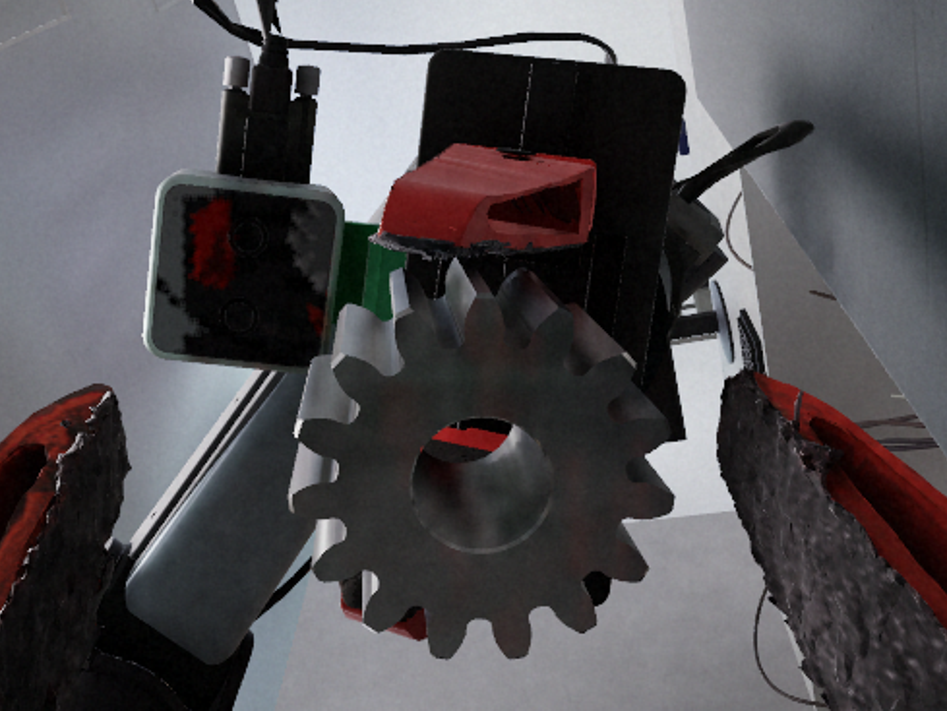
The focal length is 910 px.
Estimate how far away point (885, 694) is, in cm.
6.6
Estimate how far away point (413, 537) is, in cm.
10.0
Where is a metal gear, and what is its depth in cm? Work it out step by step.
Location: (545, 481)
Endpoints: (337, 331), (582, 577)
Size in the image = sqrt((582 - 337)^2 + (577 - 331)^2) = 347 px
Real size: about 3.8 cm
Depth = focal length * real size / size in the image = 910 * 3.8 / 347 = 10.0 cm
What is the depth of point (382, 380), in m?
0.10
